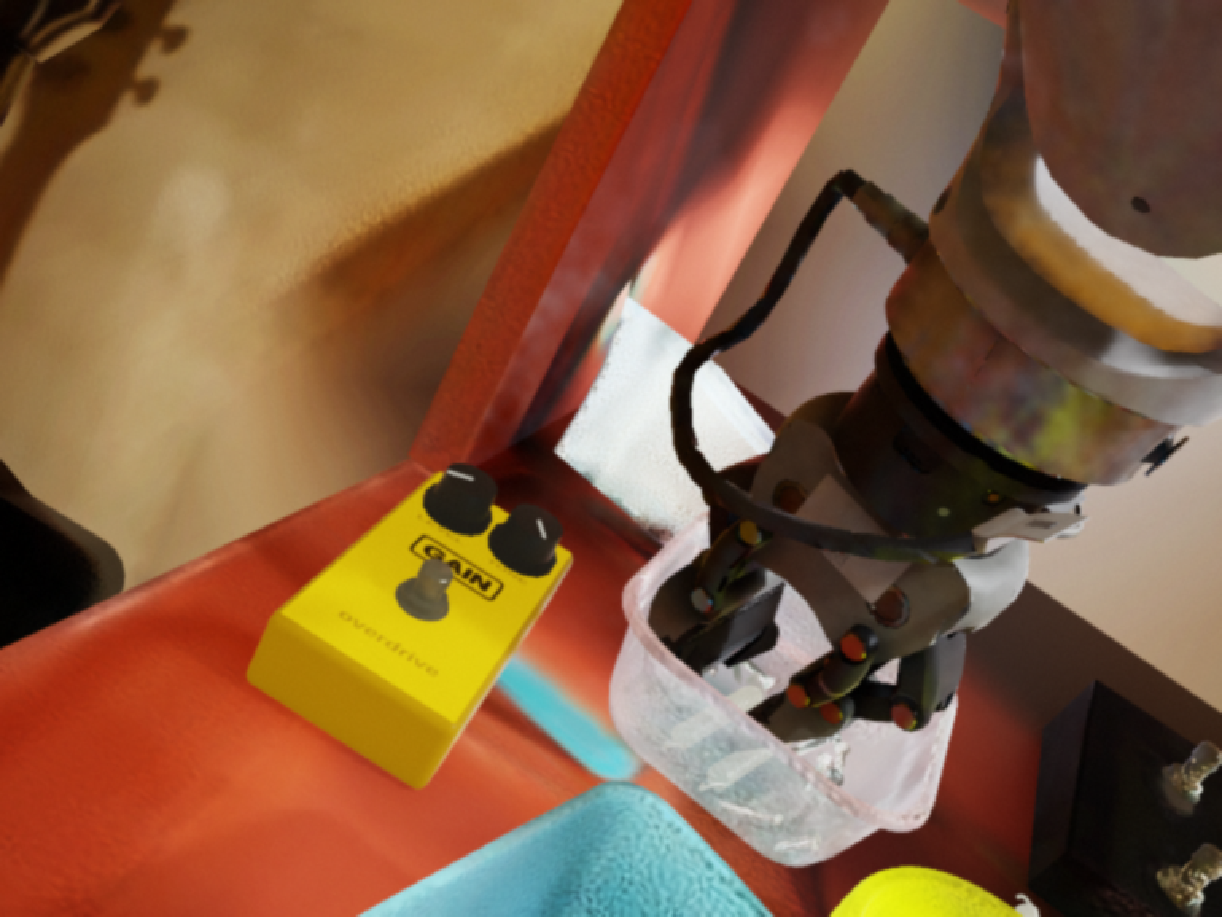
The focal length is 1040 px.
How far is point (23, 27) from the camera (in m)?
0.685
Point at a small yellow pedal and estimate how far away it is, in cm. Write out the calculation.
Location: (368, 631)
Edge pixels: (339, 557), (505, 668)
Size in pixels = √((505 − 339)² + (668 − 557)²) = 200 px
True size ≈ 5.9 cm
Depth = focal length × true size / size in pixels = 1040 × 5.9 / 200 = 30.7 cm
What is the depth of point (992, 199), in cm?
23.6
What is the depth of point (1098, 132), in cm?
18.9
